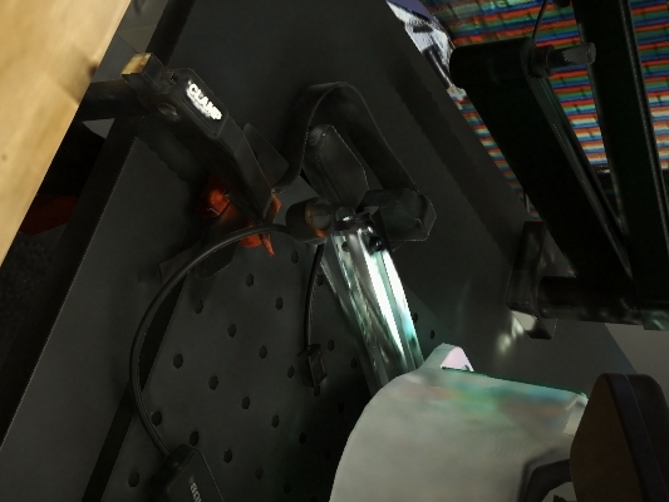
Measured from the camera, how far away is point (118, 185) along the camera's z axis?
1.152 ft

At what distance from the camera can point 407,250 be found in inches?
21.54

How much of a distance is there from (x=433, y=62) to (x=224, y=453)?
3.465ft

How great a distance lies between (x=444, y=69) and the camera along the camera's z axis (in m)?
1.386

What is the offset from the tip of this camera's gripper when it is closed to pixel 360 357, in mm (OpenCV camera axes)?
(24, 46, 355)

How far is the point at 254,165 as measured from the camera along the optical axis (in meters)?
0.369

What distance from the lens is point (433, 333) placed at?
0.557 metres

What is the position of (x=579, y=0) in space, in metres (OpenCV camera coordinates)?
(0.144, -0.147, 0.517)

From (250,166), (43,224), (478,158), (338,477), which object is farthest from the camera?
(478,158)

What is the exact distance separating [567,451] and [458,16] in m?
1.089

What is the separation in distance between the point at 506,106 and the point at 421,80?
0.237 ft

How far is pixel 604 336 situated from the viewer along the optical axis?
88.0 centimetres

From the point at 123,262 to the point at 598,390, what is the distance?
0.271 m

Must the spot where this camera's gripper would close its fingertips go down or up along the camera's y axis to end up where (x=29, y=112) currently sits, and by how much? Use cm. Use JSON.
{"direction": "up", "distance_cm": 6.4}

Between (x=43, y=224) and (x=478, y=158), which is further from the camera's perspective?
(x=478, y=158)

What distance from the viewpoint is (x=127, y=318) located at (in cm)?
35.6

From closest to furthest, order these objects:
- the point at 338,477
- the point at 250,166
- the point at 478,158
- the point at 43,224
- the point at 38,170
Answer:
the point at 38,170 < the point at 250,166 < the point at 338,477 < the point at 43,224 < the point at 478,158

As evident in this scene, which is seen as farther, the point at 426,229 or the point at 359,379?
the point at 359,379

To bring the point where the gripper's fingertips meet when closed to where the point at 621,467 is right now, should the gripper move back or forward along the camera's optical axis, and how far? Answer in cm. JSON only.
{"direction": "back", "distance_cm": 2.1}

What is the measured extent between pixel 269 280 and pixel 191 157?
0.071 m

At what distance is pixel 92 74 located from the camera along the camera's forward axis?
0.350 m

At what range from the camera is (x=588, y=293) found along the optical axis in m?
0.658

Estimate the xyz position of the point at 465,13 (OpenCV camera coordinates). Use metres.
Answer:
(0.200, -0.365, 1.348)

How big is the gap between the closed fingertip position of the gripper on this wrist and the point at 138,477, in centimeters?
24.9

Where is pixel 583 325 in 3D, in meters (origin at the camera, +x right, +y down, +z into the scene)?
(0.233, 0.070, 0.826)

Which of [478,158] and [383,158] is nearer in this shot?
[383,158]

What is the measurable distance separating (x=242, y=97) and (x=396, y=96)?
0.145 m
